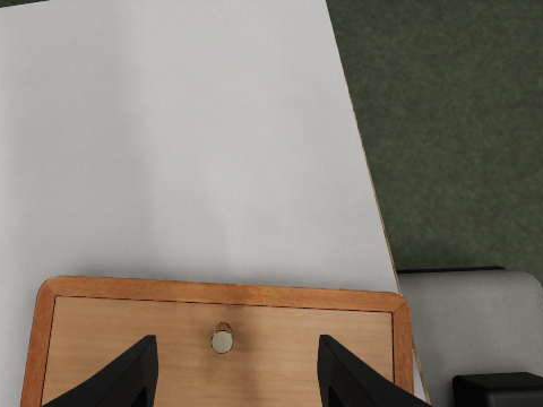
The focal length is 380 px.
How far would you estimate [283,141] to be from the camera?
212 mm

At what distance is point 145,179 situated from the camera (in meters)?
0.20

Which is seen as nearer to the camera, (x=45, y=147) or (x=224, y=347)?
(x=224, y=347)

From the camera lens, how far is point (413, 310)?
0.64 metres

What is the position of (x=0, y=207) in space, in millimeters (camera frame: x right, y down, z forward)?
(-142, 2, 188)

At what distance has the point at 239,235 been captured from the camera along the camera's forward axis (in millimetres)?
199

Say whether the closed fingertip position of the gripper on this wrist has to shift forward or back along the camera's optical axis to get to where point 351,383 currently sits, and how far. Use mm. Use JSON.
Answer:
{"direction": "back", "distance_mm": 31}

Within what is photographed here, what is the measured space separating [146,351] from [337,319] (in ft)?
0.33

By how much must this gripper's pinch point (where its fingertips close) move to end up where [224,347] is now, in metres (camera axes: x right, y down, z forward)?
(-0.006, 0.004, 0.014)

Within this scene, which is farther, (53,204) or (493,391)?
(493,391)

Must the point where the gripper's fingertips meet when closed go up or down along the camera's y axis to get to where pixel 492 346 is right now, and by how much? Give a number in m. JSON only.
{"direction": "down", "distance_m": 0.184}

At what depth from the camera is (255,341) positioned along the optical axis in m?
0.17

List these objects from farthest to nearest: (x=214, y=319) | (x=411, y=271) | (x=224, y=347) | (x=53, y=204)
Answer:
(x=411, y=271) → (x=53, y=204) → (x=214, y=319) → (x=224, y=347)

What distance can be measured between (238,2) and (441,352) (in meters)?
0.61

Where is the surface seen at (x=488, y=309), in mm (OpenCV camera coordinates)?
(351, 173, 653)

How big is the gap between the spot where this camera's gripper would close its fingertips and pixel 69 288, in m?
0.10

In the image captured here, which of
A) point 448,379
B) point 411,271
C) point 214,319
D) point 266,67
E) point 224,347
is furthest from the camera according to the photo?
point 411,271

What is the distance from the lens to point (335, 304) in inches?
7.00

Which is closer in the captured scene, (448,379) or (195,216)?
(195,216)

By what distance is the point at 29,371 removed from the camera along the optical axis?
15.8 centimetres

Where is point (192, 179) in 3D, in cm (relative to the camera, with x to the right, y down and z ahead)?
(-4.3, -1.3, 20.2)

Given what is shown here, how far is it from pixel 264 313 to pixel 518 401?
0.55 metres

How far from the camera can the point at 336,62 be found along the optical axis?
0.735 ft

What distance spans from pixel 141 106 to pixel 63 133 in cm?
4.5

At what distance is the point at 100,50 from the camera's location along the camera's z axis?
21.0cm

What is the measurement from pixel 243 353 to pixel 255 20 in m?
0.18

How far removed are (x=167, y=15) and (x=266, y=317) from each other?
17.8 centimetres
